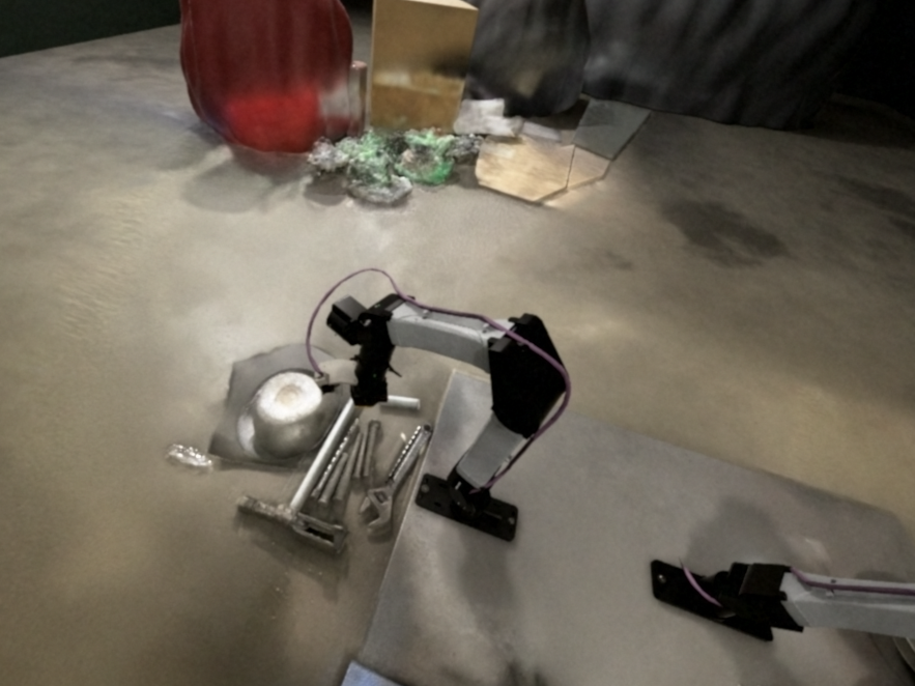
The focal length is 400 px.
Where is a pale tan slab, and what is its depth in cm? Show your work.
Position in the image: (511, 161)
Edges: (477, 159), (567, 179)
Size in the image = √((567 - 477)² + (179 - 159)²) = 92 px
True size ≈ 43.1 cm
Distance from the camera = focal length × true size / size in the image = 400 × 43.1 / 92 = 187.4 cm
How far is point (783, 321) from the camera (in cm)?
136.9
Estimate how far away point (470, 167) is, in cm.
191.3
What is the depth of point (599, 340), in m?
1.190
